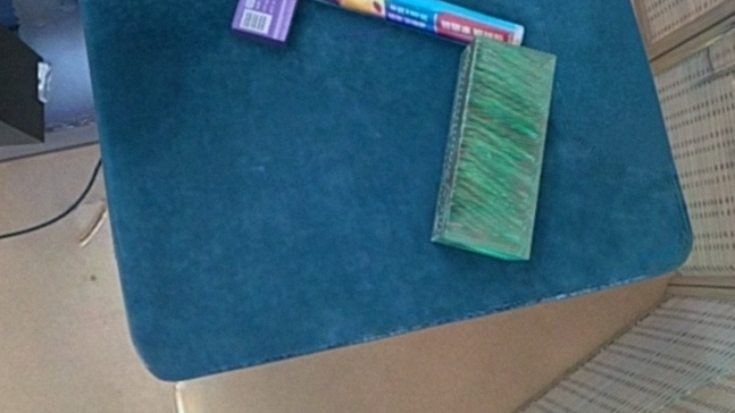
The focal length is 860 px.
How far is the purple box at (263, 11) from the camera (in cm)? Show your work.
Actual size ~ 7.0 cm
Opposite edges: (237, 4), (293, 20)
Size in the image = sqrt((293 - 237)**2 + (20 - 4)**2) = 58 px
Depth = focal length * actual size / size in the image = 860 * 7.0 / 58 = 103.8 cm
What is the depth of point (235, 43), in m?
1.092
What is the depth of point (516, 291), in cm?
106.6
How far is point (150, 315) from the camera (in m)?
1.022
